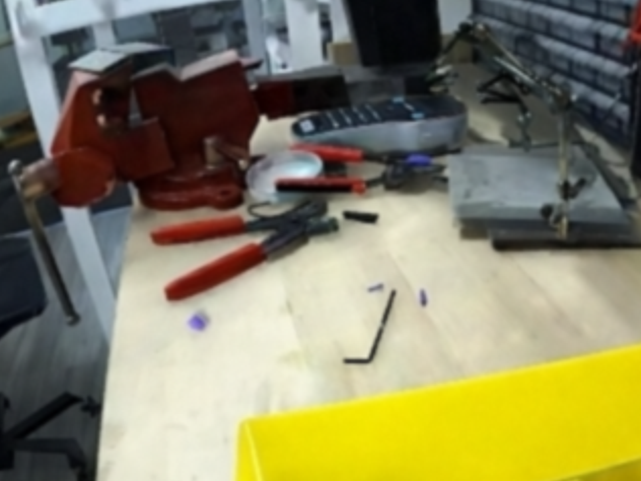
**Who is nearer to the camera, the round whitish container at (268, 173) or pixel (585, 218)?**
pixel (585, 218)

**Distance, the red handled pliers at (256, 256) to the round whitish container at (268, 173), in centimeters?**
17.6 cm

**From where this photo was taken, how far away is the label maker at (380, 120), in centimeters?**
66.4 cm

